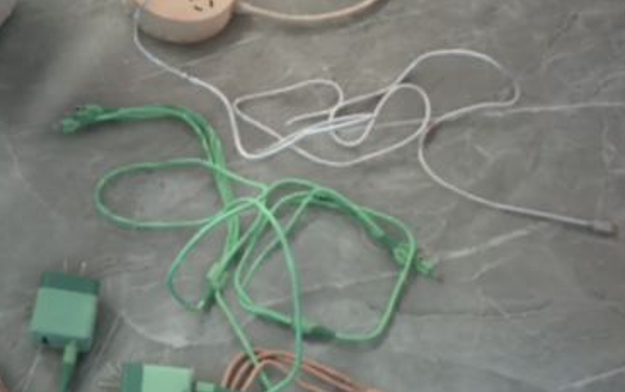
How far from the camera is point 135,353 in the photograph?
557 mm

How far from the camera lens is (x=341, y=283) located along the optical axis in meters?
0.63

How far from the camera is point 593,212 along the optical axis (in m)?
0.73

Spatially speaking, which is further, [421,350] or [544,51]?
[544,51]

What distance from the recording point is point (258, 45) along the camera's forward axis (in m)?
0.73

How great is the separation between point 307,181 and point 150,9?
0.20 m

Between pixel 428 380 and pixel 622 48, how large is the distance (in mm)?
426

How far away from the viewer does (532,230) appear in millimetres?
703

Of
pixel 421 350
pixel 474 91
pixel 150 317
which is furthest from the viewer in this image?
pixel 474 91

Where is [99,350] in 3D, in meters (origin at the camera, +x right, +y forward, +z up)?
(-0.146, 0.551, -0.106)

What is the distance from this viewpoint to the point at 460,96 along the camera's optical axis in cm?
76.2

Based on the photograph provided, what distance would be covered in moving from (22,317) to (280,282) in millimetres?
188

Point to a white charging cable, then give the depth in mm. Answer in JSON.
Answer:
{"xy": [596, 227], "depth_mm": 714}

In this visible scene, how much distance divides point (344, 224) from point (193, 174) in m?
0.12

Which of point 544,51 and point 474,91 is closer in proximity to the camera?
point 474,91

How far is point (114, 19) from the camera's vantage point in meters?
0.71

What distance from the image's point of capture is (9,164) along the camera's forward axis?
60.6cm

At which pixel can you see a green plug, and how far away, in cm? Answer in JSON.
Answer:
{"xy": [63, 295], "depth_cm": 53.6}

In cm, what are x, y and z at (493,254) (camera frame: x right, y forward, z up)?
(14.1, 68.0, -4.6)
